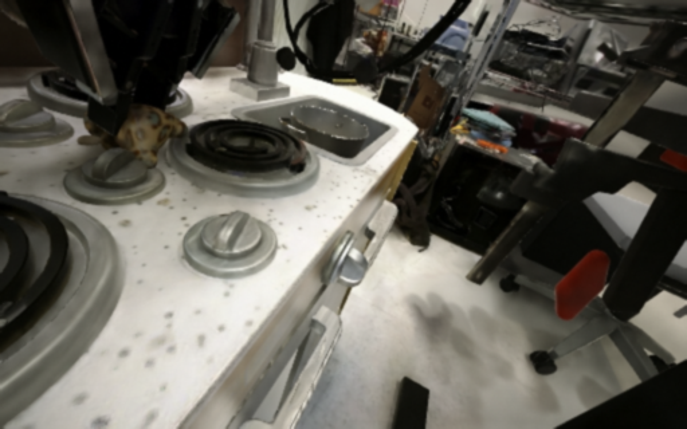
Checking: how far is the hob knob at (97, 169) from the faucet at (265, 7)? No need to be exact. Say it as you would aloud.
Thirty-four centimetres.
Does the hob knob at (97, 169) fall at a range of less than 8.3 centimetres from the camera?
No.
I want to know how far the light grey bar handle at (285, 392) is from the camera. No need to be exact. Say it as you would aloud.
Forty-three centimetres.
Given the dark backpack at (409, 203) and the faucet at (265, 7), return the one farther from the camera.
The dark backpack.
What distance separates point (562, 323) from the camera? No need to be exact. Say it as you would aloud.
One hundred seven centimetres.
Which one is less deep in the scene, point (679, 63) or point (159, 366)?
Point (159, 366).
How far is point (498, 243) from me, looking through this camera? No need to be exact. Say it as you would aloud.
Twenty-eight centimetres.
